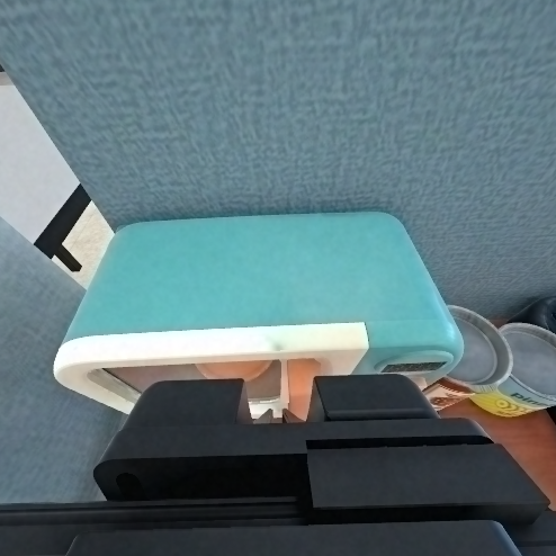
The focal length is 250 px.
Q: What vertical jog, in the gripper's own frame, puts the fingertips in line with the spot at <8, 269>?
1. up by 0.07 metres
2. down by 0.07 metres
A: 1.
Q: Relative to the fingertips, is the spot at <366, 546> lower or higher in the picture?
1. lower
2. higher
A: 1.
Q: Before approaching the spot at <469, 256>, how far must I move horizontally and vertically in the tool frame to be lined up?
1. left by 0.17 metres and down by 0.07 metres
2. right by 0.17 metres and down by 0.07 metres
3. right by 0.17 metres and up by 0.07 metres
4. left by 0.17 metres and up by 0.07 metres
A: 3.
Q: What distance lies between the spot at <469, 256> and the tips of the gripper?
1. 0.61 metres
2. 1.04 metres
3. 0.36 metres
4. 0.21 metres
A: 4.
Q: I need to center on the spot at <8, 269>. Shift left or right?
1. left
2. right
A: 1.
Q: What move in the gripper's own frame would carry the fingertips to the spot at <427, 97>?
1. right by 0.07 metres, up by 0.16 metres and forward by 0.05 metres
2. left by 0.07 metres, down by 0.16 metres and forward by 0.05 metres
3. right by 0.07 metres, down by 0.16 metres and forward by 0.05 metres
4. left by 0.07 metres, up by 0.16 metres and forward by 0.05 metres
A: 1.
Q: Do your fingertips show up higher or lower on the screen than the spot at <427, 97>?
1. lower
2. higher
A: 1.
